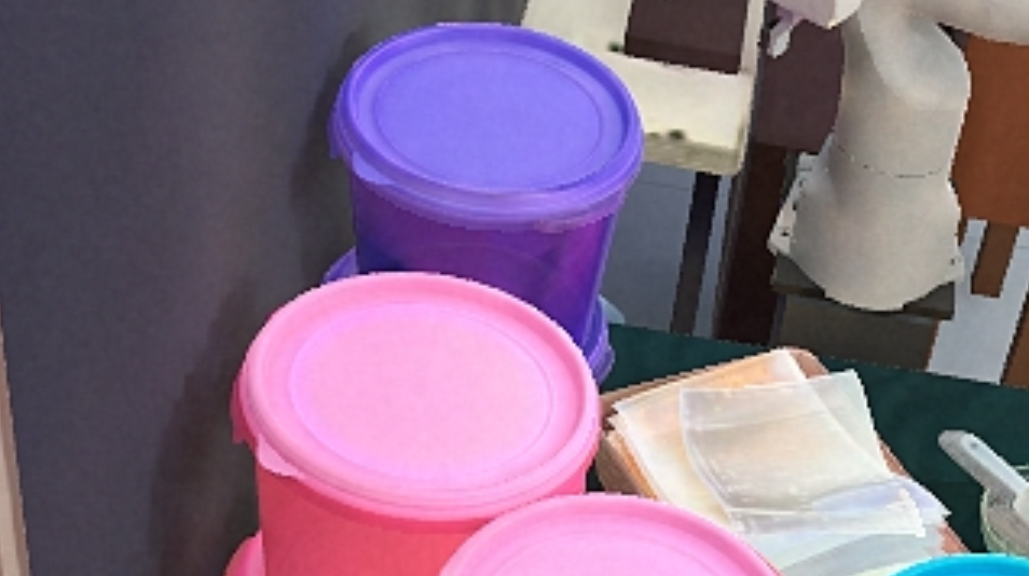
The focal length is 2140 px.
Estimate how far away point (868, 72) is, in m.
1.83
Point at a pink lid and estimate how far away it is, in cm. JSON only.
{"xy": [480, 425], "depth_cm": 126.3}
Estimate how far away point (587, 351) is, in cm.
158.7
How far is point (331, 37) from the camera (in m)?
1.48
